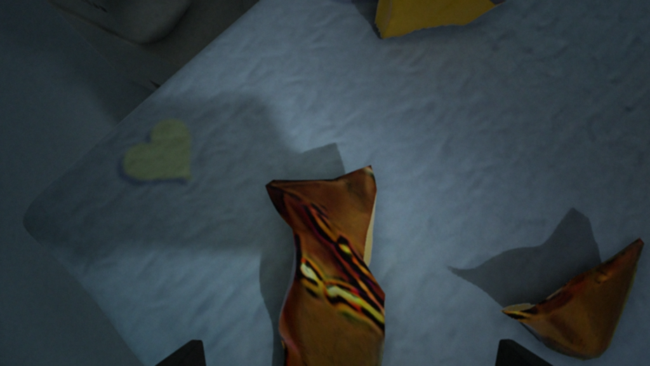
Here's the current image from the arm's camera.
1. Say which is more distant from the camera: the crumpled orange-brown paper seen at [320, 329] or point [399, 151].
point [399, 151]
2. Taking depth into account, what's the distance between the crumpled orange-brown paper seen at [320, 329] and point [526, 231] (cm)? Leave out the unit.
12.1
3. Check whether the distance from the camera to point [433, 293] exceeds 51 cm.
No.
